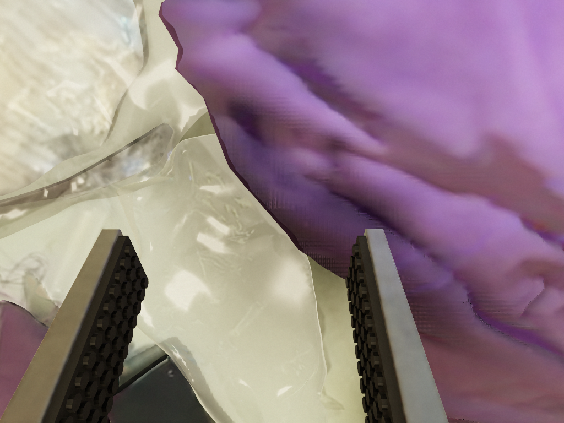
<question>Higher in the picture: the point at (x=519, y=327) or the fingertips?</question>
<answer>The fingertips.</answer>
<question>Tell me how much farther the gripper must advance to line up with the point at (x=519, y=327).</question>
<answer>2 cm.</answer>
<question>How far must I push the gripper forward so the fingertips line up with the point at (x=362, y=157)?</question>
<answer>6 cm.</answer>
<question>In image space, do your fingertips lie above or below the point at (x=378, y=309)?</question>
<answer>Above.</answer>
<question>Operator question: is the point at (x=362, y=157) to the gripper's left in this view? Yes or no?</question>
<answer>No.</answer>
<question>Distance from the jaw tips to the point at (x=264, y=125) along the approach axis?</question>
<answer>8 cm.</answer>
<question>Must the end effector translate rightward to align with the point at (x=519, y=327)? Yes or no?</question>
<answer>Yes.</answer>
